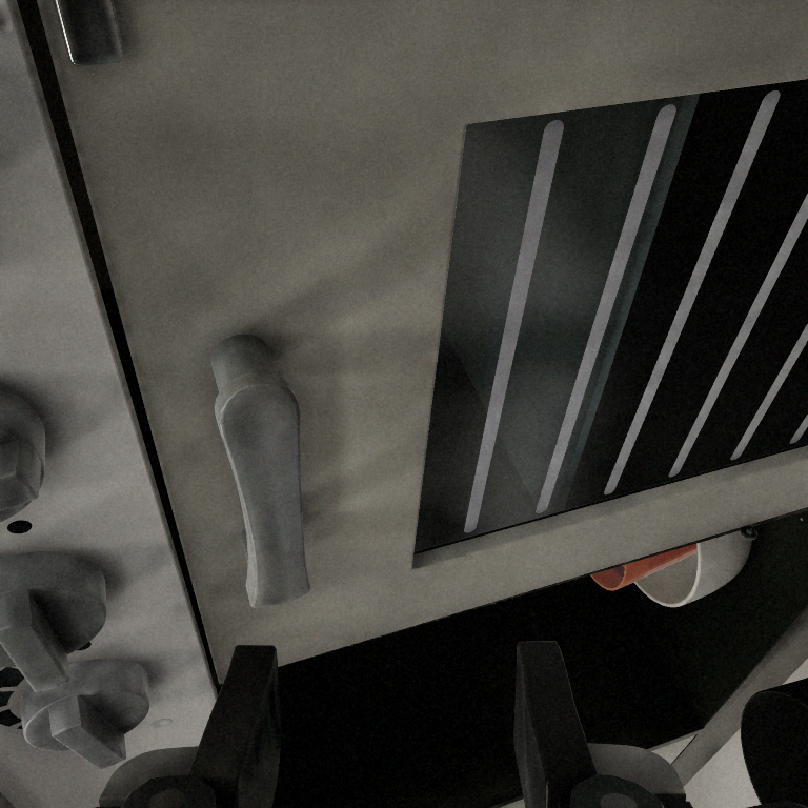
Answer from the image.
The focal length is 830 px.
### Could you tell me how far to the left or right point x=12, y=318 is from the fingers (centimetres)? Just the number. Count left as positive.
8.1

### The stove knob at x=40, y=613, relative to the gripper: left side or right side?
left

### fingers to point x=35, y=5 how far
Answer in centimetres. Just the number.
35.9

### Project the fingertip-to-stove knob at x=40, y=613 vector onto the approach axis: how long is it (centimetres)? Just the number.
7.6

### How far is it from the fingertips to point x=334, y=97 (centimetres)? Just the number.
11.4

### depth from camera for point x=12, y=318
Answer in centimetres. Just the number.
17.4

### Which way in the onboard image, up or down, gets the tool pointing at point x=12, y=318?
up

